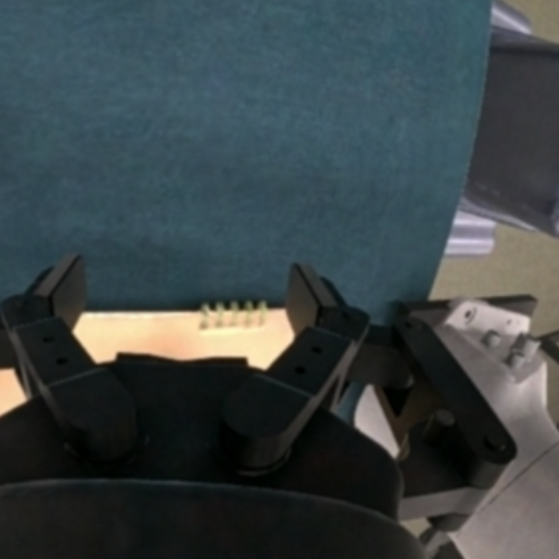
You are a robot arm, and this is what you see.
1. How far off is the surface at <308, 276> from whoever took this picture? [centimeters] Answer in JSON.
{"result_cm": 14.1}
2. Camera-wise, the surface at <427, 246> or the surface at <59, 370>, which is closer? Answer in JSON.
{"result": "surface at <59, 370>"}
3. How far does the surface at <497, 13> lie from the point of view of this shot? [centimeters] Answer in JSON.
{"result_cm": 60.6}
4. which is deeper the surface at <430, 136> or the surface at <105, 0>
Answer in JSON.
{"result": "surface at <430, 136>"}
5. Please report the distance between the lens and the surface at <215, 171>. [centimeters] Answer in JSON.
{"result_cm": 21.4}
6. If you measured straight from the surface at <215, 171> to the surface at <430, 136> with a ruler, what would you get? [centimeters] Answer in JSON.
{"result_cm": 15.6}
